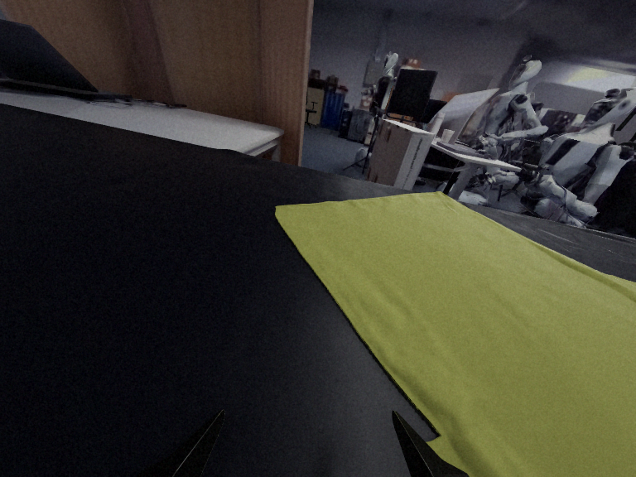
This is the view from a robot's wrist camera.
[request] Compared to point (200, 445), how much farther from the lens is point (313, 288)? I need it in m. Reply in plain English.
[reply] Something like 0.133 m.
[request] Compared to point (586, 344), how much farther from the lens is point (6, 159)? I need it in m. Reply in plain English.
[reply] Something like 0.115 m.
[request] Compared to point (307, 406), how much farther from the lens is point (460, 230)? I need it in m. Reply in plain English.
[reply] Something like 0.248 m.
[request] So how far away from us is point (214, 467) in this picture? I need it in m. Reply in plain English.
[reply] The depth is 0.105 m.
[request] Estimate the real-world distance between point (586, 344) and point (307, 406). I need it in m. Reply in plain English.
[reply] Around 0.300 m, point to point.
